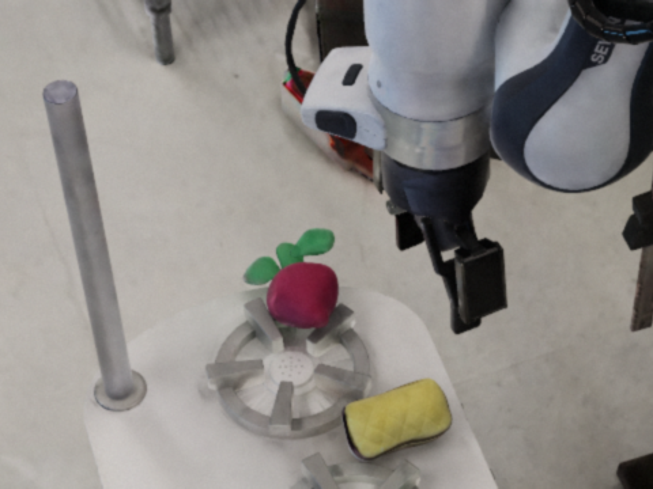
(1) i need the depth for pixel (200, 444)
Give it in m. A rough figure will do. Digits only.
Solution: 1.7
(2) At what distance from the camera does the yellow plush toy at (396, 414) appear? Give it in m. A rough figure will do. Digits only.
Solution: 1.6
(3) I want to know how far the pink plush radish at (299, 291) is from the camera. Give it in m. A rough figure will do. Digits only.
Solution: 1.7
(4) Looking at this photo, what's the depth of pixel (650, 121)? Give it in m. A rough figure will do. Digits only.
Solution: 1.2
